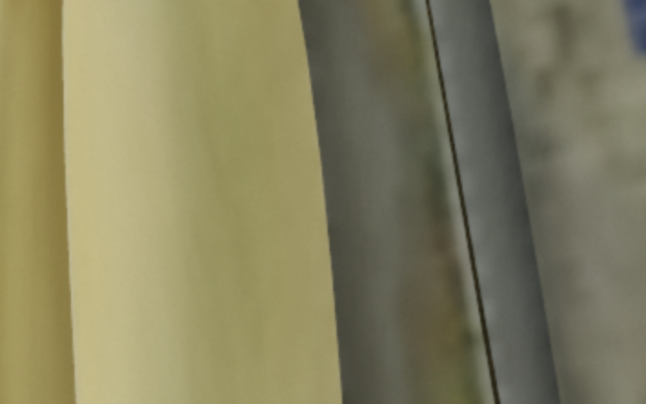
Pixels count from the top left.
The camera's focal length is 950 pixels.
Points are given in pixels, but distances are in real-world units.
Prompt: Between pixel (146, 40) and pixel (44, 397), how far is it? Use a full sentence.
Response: Going straight from pixel (44, 397) to pixel (146, 40) covers 49 mm.

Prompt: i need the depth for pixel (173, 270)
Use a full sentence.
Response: The distance between the lens and pixel (173, 270) is 108 mm.

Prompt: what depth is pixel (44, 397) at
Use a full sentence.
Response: Seen from the camera, pixel (44, 397) lies at a depth of 124 mm.

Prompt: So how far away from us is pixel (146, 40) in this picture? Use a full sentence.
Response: From the viewpoint of this photo, pixel (146, 40) is 112 mm away.

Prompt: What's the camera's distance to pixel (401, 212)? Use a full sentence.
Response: In this image, the depth of pixel (401, 212) is roughly 143 mm.

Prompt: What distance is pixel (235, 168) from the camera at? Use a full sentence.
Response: Pixel (235, 168) appears at a camera distance of 110 mm.

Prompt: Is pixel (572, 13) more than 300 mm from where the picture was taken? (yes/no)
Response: no

